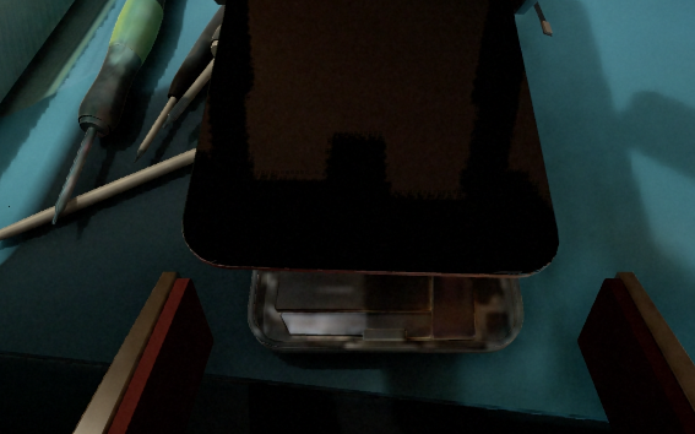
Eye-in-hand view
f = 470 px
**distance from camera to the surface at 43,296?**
14.9 cm.

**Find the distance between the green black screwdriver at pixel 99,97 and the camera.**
17.2 cm.

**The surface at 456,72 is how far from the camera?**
11.8 cm.

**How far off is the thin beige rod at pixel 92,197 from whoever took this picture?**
16.1 cm.

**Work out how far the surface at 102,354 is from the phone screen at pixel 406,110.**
10.9 cm.

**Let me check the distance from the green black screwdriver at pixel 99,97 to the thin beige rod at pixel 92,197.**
3.7 cm.

